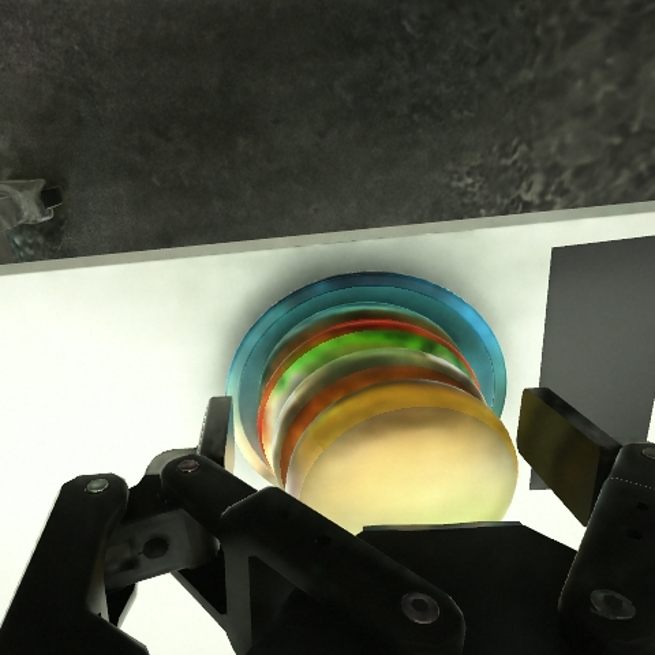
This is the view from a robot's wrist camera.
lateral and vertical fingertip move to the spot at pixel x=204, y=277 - Left: 5.6 cm, up: 3.6 cm
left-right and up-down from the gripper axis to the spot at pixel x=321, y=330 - Left: 1.6 cm, up: 2.3 cm
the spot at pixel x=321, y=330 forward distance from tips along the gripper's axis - 0.6 cm
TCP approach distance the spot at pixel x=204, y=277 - 2.7 cm
